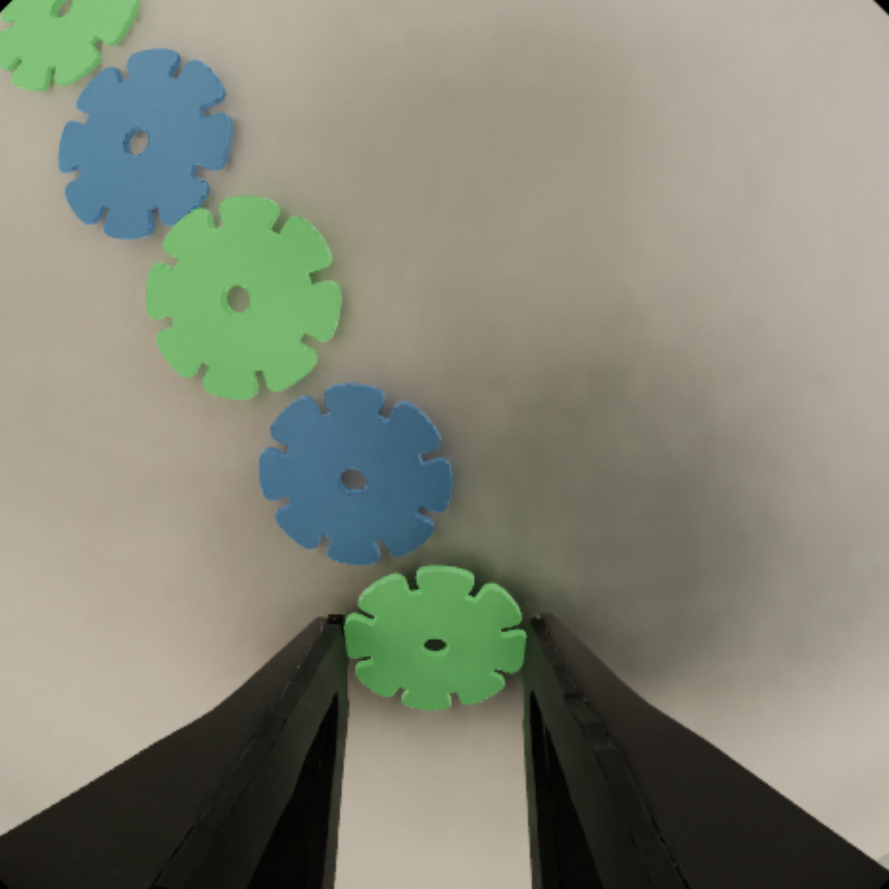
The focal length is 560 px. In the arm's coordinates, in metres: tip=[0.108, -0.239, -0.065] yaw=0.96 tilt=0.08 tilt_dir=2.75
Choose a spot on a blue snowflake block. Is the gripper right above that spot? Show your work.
Blue snowflake block: pixel (108, 93)
Where the gripper would land: (437, 611)
Gap right in the image ≈ -0.053 m
Gap up in the image ≈ 0.100 m
Image right, in the arm's axes = (cos(yaw), sin(yaw)) = (cos(0.96), sin(0.96)) = (0.574, 0.819)
Image up, in the arm's axes = (-sin(yaw), cos(yaw)) = (-0.819, 0.574)
Move = gap right × image right + gap up × image up = -0.053 × (0.574, 0.819) + 0.100 × (-0.819, 0.574) = (-0.112, 0.014) m
New position = tip + move = (0.108, -0.239) + (-0.112, 0.014) = (-0.004, -0.225) m
Distance to move = √((-0.112)² + 0.014²) = 0.113 m
Lined up (within 0.02 m)? 0.113 ≥ 0.02, so no
